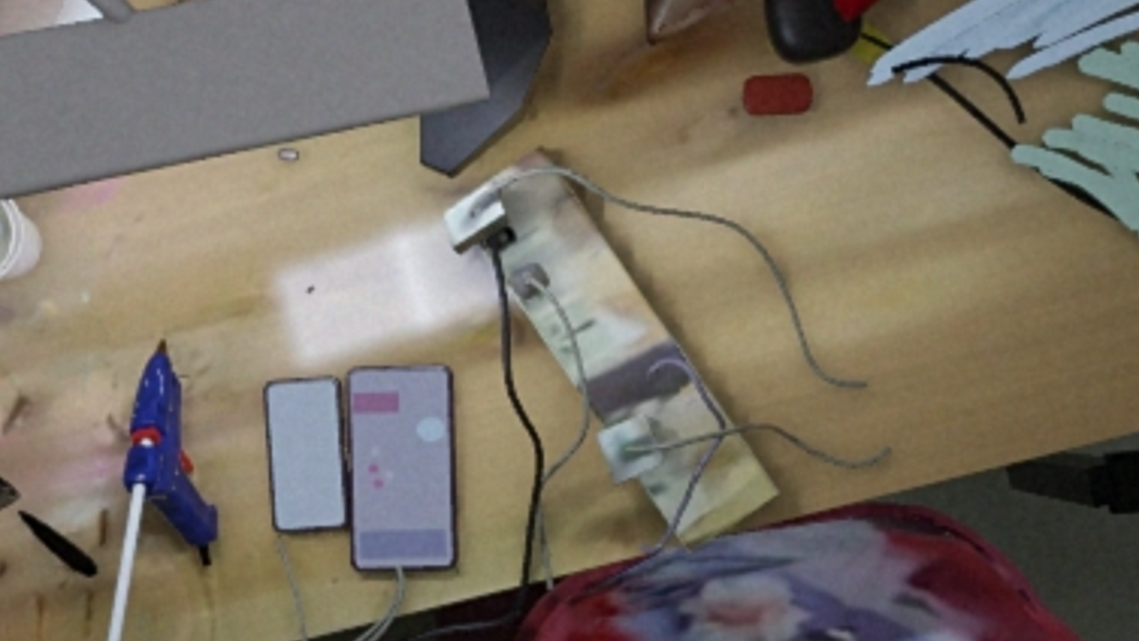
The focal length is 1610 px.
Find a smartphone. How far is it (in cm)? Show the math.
Pixel: (400, 436)
Edges: (403, 366), (403, 571)
Apparent size = 571 - 366 = 205 px
True size ≈ 15.0 cm
Distance = focal length · true size / apparent size = 1610 · 15.0 / 205 = 117.8 cm
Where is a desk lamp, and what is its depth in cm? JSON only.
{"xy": [10, 110], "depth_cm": 78.9}
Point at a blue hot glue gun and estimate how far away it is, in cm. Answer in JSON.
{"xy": [197, 521], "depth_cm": 114.7}
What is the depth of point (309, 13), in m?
0.823
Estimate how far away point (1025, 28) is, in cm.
116.6
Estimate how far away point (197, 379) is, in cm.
119.3
